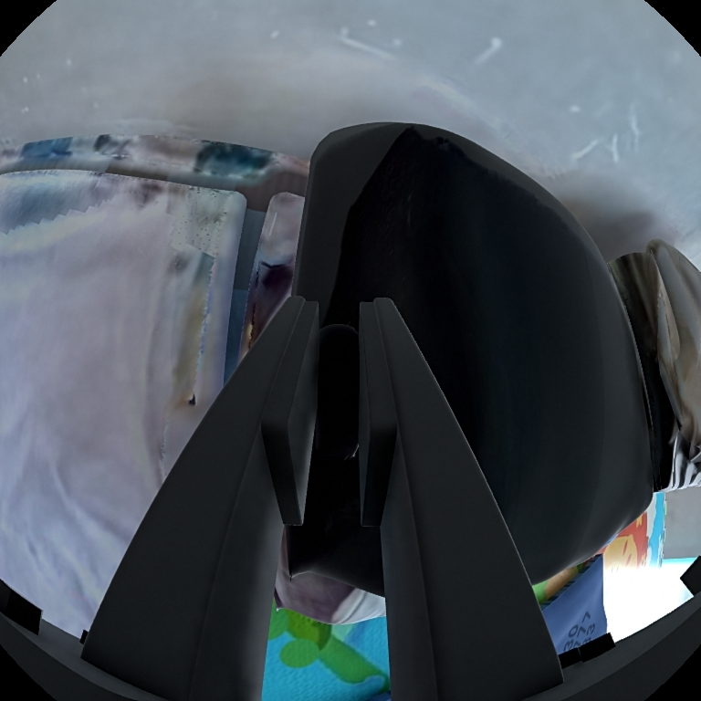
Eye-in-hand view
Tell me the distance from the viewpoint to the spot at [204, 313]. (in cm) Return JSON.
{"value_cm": 14.8}
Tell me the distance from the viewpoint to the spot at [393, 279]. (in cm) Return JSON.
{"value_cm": 9.8}
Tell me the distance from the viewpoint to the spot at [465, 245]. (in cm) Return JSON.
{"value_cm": 10.7}
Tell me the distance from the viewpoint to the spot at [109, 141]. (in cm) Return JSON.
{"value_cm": 16.0}
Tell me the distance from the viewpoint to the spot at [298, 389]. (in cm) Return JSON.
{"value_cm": 4.2}
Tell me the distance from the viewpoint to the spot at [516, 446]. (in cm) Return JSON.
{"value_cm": 8.4}
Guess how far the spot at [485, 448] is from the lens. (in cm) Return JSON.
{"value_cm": 8.0}
